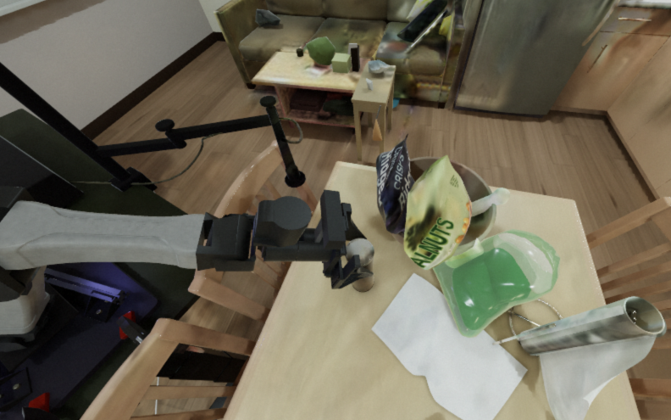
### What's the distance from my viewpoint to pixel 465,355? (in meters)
0.496

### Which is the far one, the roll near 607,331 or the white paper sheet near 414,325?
white paper sheet

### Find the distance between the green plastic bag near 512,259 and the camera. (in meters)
0.436

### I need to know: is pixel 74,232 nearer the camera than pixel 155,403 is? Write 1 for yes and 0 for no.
1

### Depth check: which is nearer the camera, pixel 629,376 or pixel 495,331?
pixel 495,331

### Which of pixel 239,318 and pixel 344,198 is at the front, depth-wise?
pixel 344,198

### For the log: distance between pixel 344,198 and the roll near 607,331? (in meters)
0.609

